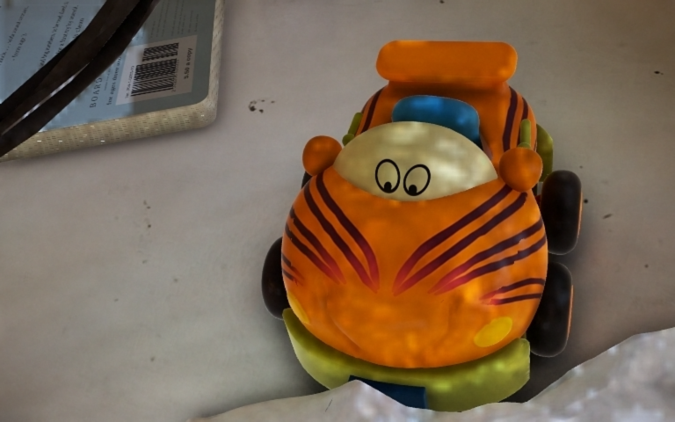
The direct distance between the orange toy car located at column 447, row 146 and pixel column 618, row 144 works out to 4.8 inches.
The estimated depth of pixel column 212, row 383 from the camera is 10.0 inches.
The orange toy car located at column 447, row 146 and pixel column 618, row 144 differ in depth, and the closer of them is the orange toy car located at column 447, row 146.
